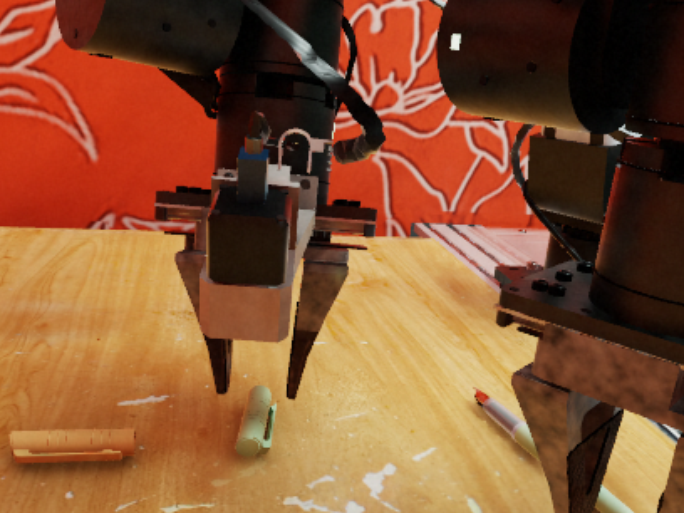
<question>What is the depth value of the orange pen cap at <104, 441>?</question>
<answer>~329 mm.</answer>
<question>Does the camera see the spot at pixel <51, 190> at a greater distance than the spot at pixel <160, 207>? Reply YES or NO.</question>
<answer>YES.</answer>
<question>does the camera sit more than 200 mm from the light green pen cap at <255, 440>
Reply YES or NO.</question>
<answer>YES.</answer>
<question>If I'm looking through this camera, how far away is the spot at pixel <460, 22>?</question>
<answer>~264 mm.</answer>
